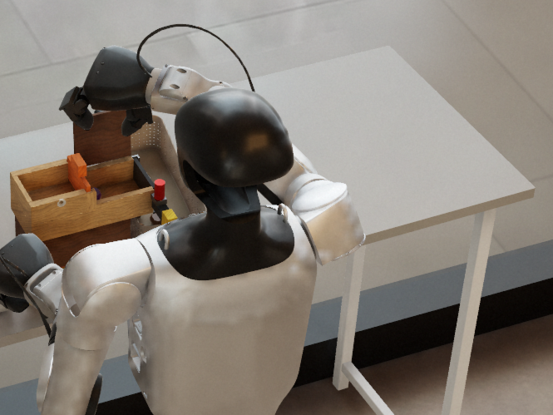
Operator: Depth reading at point <402, 407>?
Robot: About 11.6 ft
Operator: How far do you reckon point <92, 397> is from point <91, 205>?
Robot: About 1.3 ft
Operator: which one closer to camera, point <148, 243> or point <91, 205>?
Robot: Point <148, 243>
Operator: What is the distance between point <148, 243> and point <162, 412>, measured point to point?
Robot: About 0.7 ft
Operator: Depth estimate for point <260, 256>, please.
Robot: About 7.2 ft
Operator: What's the camera depth reading for point <92, 397>?
Robot: About 7.5 ft
Operator: What's the distance to point <269, 234> from the camera position?
Robot: About 7.2 ft
